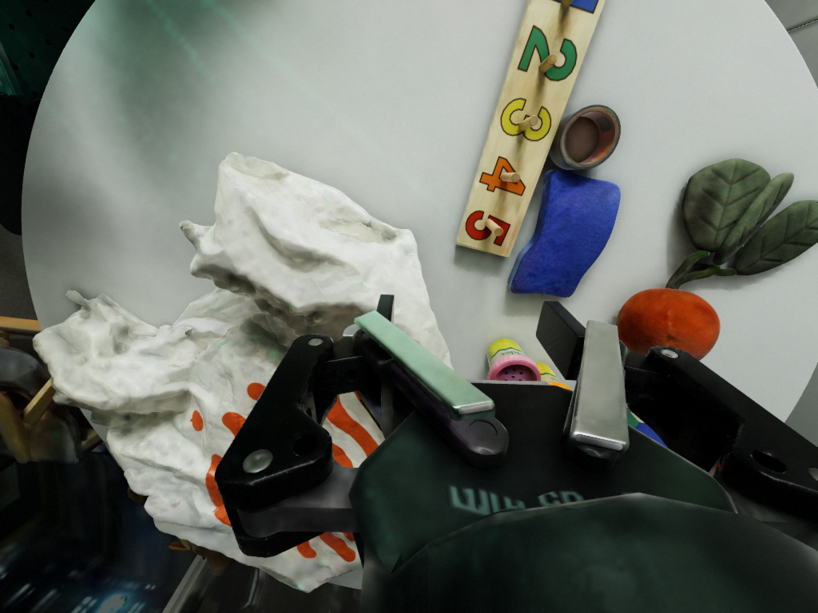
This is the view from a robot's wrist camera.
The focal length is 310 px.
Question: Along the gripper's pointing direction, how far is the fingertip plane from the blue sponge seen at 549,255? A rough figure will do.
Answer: 0.14 meters

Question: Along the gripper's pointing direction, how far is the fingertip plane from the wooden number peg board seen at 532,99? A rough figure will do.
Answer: 0.15 meters

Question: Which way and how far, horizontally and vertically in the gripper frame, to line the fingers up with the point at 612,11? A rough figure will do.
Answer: right: 0.12 meters, up: 0.17 meters

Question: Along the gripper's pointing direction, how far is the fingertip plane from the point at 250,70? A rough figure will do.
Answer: 0.18 meters

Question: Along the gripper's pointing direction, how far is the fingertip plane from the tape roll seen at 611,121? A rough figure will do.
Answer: 0.13 meters

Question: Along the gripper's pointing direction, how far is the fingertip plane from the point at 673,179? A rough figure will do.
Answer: 0.15 meters

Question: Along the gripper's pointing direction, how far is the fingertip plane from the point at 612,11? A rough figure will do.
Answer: 0.16 meters

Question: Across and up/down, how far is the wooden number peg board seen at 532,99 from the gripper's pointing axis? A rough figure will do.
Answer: right: 0.07 meters, up: 0.11 meters

